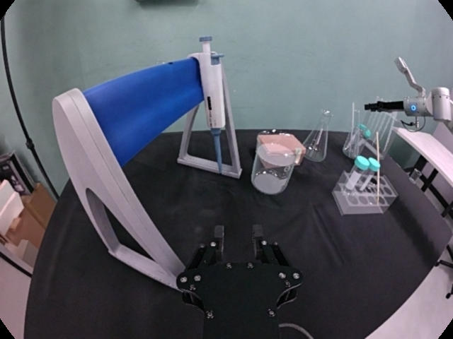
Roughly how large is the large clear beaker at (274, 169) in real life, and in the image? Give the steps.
Real span ≈ 14.0 cm
Edges: (271, 194), (281, 131)
Apparent span = sqrt((281 - 271)^2 + (194 - 131)^2) = 64 px
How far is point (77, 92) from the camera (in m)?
0.09
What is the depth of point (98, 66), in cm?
57.7
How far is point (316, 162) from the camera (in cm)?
51.3
